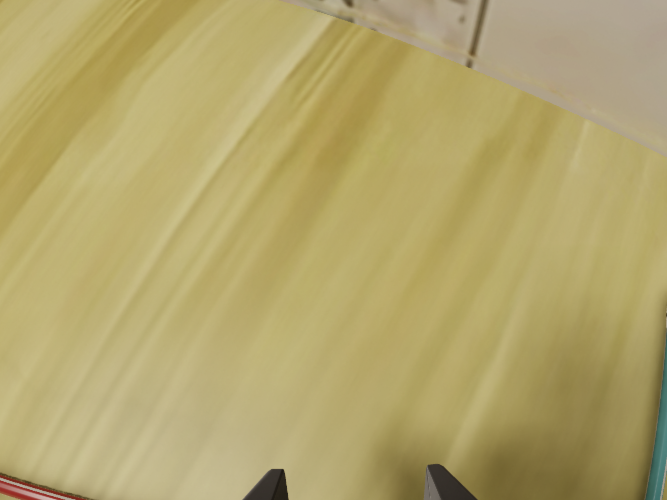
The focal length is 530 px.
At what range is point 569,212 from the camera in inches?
8.55

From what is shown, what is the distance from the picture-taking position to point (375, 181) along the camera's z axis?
8.87 inches

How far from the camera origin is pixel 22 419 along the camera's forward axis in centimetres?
18.9

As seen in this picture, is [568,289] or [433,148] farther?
[433,148]

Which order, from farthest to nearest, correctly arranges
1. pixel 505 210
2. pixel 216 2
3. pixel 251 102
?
1. pixel 216 2
2. pixel 251 102
3. pixel 505 210

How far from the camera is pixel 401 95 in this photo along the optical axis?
0.797 feet

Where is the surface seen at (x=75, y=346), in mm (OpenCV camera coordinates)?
(-107, 39, 201)

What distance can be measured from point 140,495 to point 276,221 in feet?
0.40

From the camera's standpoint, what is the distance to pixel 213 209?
0.730ft

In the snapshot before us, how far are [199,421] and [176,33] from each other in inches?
7.89

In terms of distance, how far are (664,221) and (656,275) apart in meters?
0.03

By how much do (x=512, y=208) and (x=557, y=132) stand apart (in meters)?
0.05

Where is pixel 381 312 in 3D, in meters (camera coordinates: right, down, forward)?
(0.018, 0.024, 0.203)

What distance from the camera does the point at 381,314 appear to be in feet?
0.67

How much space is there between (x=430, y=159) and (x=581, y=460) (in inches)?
5.56

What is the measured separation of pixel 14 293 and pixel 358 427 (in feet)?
0.53

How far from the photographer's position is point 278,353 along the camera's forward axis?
19.8cm

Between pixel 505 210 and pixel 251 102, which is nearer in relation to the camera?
pixel 505 210

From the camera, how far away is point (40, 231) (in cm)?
22.2

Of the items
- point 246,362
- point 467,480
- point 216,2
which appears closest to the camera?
point 467,480

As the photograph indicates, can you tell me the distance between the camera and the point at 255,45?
10.19 inches

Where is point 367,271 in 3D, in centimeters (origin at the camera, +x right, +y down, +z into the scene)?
(1.3, 0.8, 21.0)

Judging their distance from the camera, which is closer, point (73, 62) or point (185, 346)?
point (185, 346)
